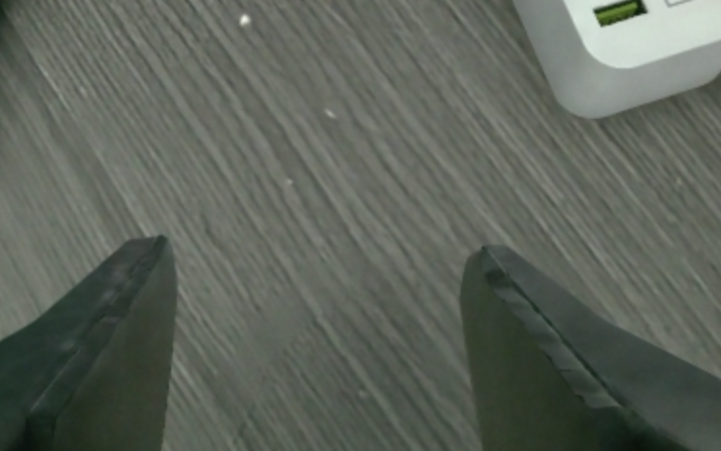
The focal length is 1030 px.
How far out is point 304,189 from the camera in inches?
10.64

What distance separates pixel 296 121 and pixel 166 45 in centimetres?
4.2

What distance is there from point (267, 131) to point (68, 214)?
0.06 metres

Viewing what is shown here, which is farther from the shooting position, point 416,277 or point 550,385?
point 416,277

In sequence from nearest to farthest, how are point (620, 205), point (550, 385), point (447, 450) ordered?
point (550, 385) < point (447, 450) < point (620, 205)

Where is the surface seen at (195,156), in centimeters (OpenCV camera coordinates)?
(-4.4, -1.8, 27.2)

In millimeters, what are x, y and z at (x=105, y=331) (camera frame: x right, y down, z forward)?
(-26, 11, 104)

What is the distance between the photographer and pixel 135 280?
123 millimetres

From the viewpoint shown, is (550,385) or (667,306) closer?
(550,385)

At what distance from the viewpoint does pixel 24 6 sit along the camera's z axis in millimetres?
282

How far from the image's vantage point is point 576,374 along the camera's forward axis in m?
0.10

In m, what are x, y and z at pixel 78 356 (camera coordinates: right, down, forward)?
(-0.027, 0.012, 0.097)

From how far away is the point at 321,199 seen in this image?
0.27 meters

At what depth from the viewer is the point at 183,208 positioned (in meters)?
0.27

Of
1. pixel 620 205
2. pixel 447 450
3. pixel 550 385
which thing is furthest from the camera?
pixel 620 205

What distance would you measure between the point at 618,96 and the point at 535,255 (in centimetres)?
4.6

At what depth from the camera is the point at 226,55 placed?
0.921ft

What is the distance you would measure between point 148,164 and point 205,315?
0.04 metres

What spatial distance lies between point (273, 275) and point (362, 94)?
0.183 feet

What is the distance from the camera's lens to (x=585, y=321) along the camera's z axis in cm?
11.0

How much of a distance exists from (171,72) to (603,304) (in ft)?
0.42

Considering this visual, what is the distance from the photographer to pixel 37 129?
272 mm
